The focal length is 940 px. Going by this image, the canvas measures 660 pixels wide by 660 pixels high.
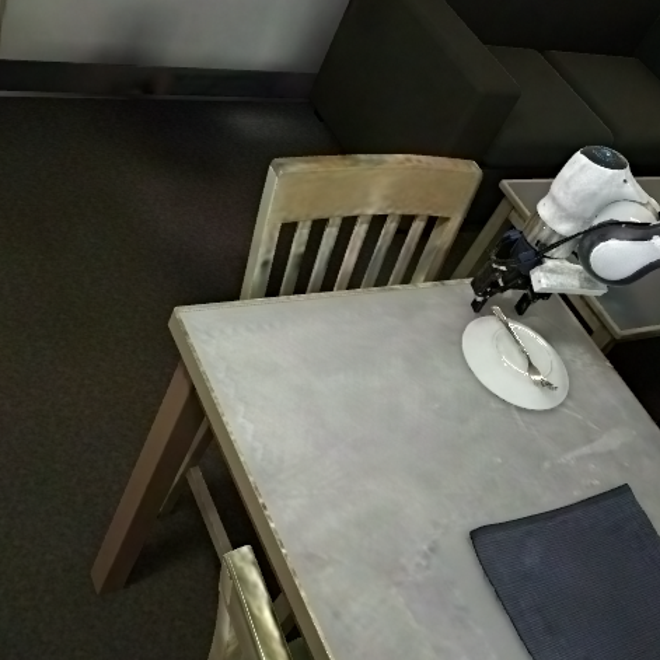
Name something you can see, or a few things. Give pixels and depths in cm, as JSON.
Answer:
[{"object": "chair", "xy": [370, 192], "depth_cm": 157.3}, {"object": "white plate", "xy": [496, 358], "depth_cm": 151.5}]

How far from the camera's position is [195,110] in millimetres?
3021

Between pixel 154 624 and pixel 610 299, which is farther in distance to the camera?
pixel 610 299

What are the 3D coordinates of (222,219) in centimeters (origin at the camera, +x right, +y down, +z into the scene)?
(-31.3, -32.1, 271.1)

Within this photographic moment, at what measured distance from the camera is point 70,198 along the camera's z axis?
2532 millimetres

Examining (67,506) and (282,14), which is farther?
(282,14)

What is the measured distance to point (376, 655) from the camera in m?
1.11

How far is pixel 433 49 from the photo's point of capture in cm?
267.3

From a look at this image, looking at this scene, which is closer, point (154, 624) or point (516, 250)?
point (516, 250)

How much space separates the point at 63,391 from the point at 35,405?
7.5 cm

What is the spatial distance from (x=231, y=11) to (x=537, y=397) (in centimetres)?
182.8

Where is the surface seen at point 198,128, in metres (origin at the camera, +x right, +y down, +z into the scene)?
(-0.419, -0.641, 2.961)

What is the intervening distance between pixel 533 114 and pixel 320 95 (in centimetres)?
72.3

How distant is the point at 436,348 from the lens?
4.959 feet

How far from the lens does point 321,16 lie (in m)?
3.01

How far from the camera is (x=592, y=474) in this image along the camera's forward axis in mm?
1454

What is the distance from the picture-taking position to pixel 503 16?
3077 millimetres

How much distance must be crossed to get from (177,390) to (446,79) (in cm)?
156.3
